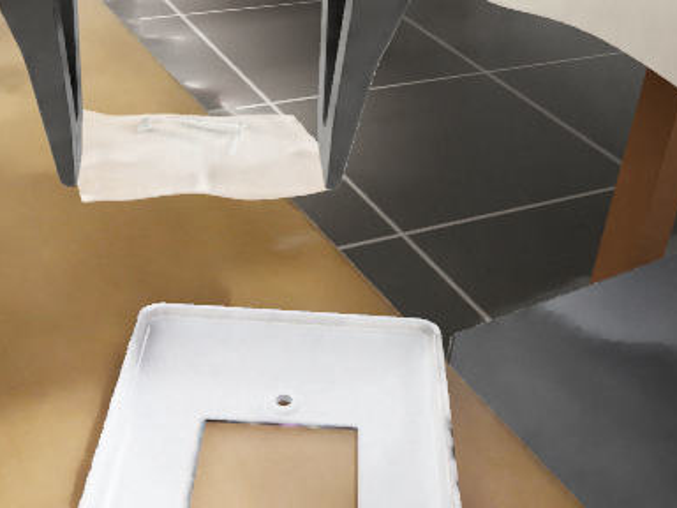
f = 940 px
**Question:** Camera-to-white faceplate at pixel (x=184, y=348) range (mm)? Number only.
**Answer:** 242

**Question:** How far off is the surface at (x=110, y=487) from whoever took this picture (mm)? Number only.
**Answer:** 202

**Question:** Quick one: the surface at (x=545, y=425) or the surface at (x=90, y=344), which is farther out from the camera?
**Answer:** surface at (x=545, y=425)

